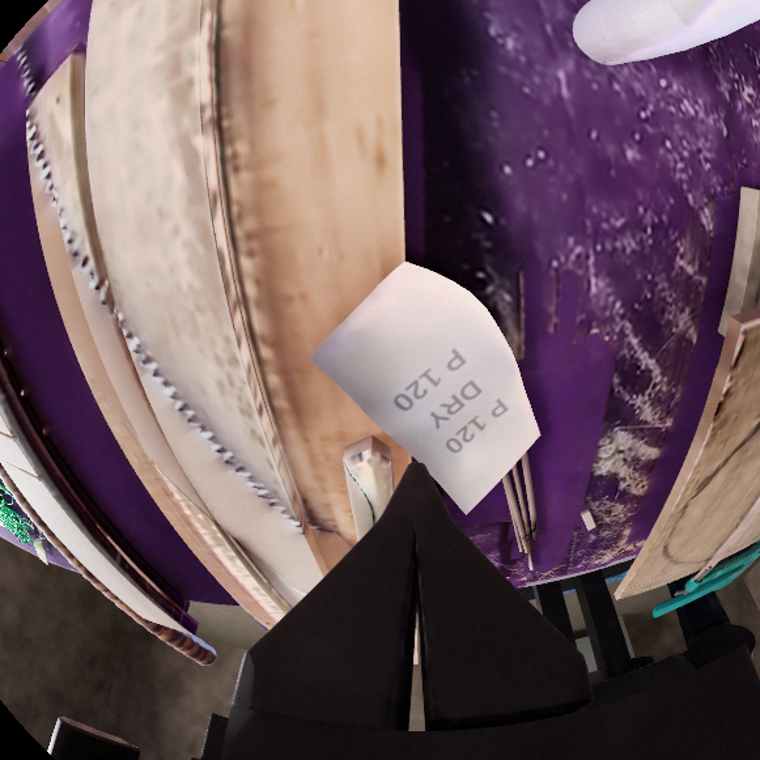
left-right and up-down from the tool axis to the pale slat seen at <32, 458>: left: 244 millimeters, down: 32 millimeters
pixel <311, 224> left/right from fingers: left: 34 millimeters
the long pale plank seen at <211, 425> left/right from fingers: left: 86 millimeters
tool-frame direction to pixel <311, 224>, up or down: up
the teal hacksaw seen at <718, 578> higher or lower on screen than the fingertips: lower
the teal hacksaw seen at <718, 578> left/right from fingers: right: 280 millimeters
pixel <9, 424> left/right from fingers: left: 247 millimeters
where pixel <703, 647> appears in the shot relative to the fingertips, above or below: below
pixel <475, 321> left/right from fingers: right: 20 millimeters
